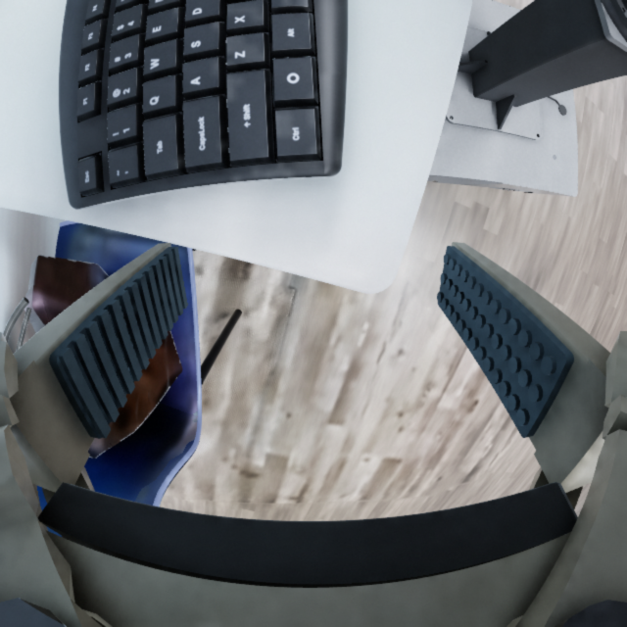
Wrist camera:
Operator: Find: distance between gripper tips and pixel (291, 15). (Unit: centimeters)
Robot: 10.8 cm.
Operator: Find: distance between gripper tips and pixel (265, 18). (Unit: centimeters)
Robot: 11.0 cm.
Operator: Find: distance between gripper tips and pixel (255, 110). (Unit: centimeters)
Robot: 6.8 cm.
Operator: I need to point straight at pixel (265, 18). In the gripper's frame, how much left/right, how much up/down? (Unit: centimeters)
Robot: 1.9 cm left, 9.7 cm up.
